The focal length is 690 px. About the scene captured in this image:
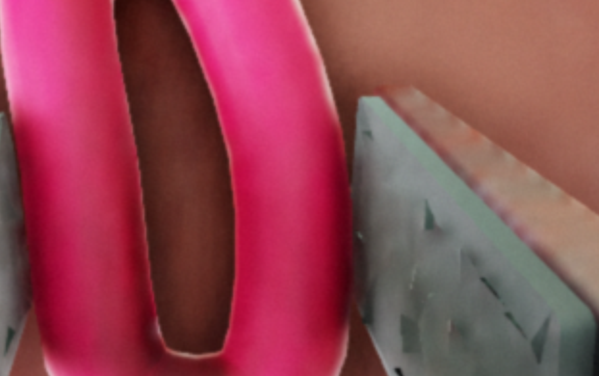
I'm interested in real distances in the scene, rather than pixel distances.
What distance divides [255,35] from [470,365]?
0.04 meters

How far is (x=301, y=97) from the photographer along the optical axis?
0.249 feet

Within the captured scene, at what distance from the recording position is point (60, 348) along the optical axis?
0.07m

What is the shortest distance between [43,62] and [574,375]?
5.7 centimetres

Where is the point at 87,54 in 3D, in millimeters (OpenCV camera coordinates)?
(-23, -14, 72)

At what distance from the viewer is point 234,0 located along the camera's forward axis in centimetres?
7.6

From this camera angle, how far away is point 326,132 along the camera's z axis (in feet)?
0.25

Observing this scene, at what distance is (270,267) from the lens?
0.07 m

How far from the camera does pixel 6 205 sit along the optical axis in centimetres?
6.8

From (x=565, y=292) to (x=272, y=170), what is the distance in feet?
0.12

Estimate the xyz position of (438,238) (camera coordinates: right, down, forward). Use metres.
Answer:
(0.010, 0.004, 0.055)

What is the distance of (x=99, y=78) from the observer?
0.07 m

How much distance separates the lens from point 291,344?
2.82 inches

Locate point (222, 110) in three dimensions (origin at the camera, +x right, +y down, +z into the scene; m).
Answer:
(-0.009, -0.009, 0.078)

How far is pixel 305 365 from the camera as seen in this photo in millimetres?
72
